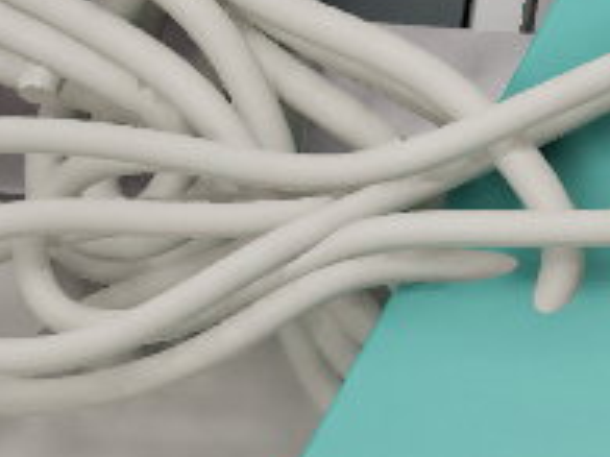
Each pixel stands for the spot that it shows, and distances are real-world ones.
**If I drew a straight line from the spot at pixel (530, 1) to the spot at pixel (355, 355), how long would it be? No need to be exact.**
approximately 9cm

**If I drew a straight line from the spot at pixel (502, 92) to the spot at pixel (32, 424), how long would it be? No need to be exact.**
approximately 10cm

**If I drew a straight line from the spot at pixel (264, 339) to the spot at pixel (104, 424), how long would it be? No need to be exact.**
approximately 5cm

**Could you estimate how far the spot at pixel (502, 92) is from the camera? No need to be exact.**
approximately 102cm

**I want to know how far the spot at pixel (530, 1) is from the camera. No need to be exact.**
approximately 103cm

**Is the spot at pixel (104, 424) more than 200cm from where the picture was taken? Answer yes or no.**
no

